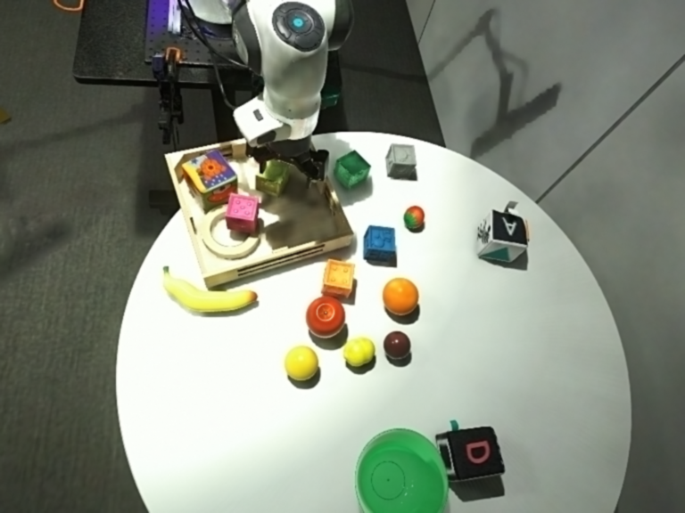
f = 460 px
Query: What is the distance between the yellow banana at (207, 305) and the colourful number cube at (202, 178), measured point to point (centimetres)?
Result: roughly 23.9 cm
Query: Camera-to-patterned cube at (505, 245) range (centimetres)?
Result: roughly 93.1 cm
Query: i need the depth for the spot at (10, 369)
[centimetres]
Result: roughly 140.5 cm
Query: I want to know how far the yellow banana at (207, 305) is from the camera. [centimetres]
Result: roughly 81.8 cm
